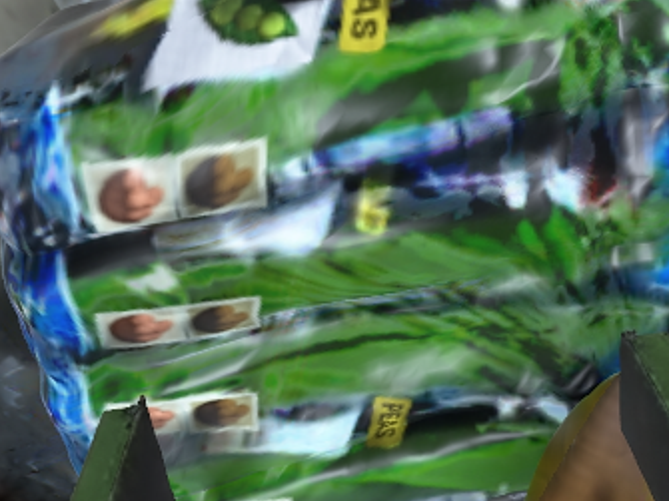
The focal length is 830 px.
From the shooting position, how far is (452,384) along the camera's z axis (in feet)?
0.885

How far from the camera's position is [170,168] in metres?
0.228

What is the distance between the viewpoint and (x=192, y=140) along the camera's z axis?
227 millimetres

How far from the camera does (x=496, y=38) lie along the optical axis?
0.219 m

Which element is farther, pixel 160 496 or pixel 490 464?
pixel 490 464

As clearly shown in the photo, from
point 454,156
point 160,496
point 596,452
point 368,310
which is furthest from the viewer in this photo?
point 368,310

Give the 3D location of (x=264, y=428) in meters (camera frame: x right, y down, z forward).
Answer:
(-0.022, 0.057, 0.276)

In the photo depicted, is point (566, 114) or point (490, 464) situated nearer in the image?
point (566, 114)

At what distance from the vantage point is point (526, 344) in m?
0.263

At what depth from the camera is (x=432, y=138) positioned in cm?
23.1

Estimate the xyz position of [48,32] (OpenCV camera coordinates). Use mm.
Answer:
(-84, -64, 248)

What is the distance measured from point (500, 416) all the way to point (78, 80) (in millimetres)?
164

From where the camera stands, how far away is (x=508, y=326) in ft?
0.858

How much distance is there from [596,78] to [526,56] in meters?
0.021

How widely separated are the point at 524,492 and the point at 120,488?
187 millimetres

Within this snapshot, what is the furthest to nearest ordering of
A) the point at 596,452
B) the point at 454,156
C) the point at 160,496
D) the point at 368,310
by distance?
1. the point at 368,310
2. the point at 454,156
3. the point at 596,452
4. the point at 160,496

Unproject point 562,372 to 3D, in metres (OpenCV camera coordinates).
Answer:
(0.072, 0.039, 0.263)

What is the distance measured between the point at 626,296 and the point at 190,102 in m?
0.142

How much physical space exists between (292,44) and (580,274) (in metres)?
0.109

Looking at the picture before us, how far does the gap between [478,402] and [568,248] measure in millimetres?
61

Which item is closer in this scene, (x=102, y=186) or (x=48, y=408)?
(x=102, y=186)

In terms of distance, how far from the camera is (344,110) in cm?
22.6

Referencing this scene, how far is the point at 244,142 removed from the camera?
0.748 feet
